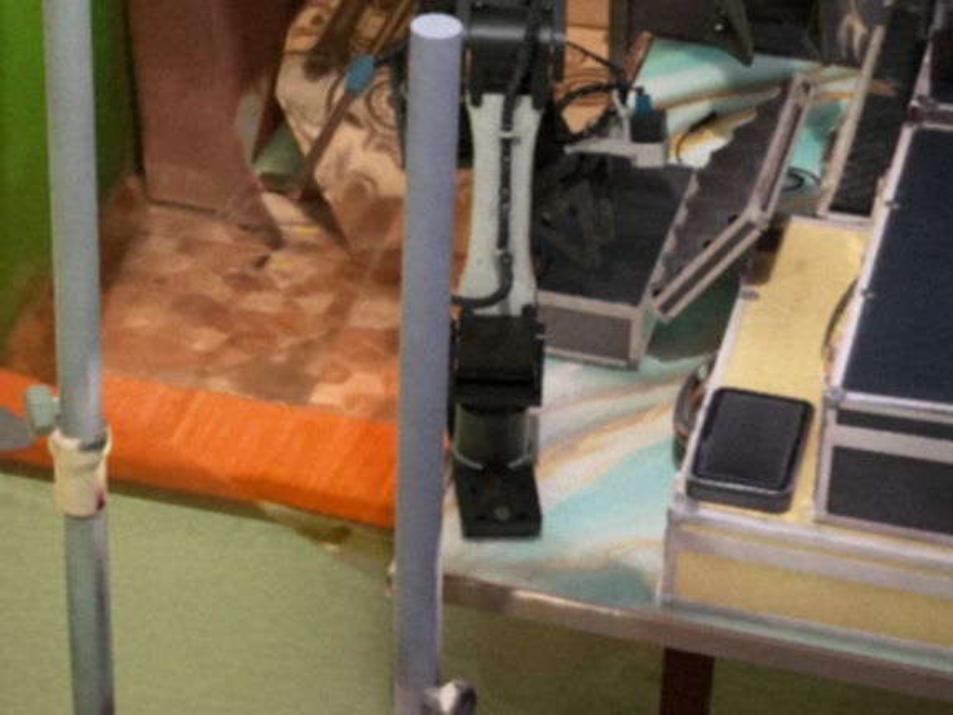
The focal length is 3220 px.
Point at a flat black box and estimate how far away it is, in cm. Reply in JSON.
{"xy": [735, 455], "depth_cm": 261.5}
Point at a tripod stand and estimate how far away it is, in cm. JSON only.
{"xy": [434, 81], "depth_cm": 215.1}
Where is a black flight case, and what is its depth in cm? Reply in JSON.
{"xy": [945, 111], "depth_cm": 290.1}
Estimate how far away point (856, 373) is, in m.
2.54
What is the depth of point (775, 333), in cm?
281.4
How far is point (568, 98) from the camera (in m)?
2.88
